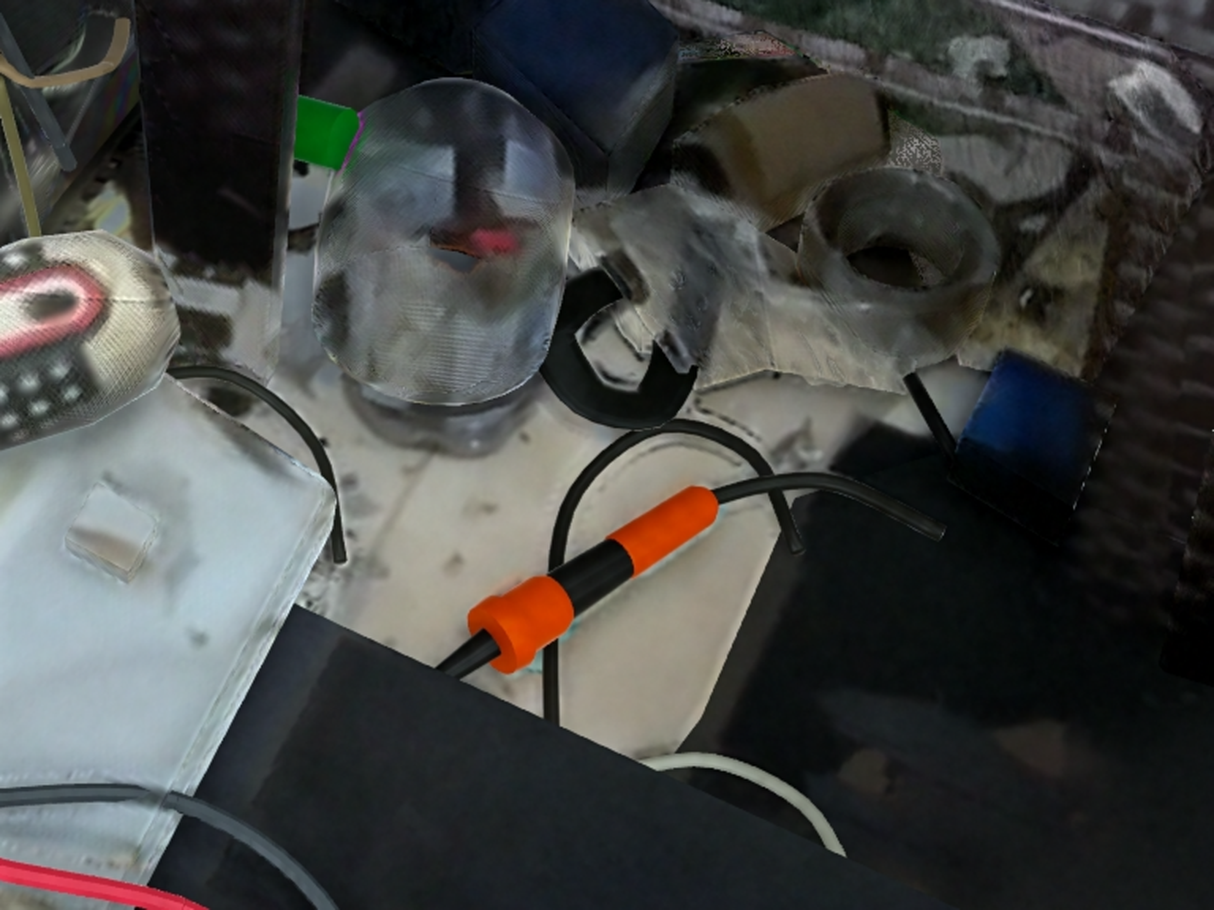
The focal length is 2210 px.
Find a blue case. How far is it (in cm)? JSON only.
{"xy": [1028, 468], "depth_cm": 97.9}
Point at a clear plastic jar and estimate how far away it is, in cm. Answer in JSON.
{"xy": [443, 179], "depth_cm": 94.2}
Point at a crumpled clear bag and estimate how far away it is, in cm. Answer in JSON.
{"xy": [745, 297], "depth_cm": 102.8}
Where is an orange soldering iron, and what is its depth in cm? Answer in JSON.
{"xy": [561, 594], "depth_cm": 92.5}
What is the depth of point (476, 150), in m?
0.956
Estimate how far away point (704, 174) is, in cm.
108.4
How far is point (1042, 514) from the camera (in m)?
0.982
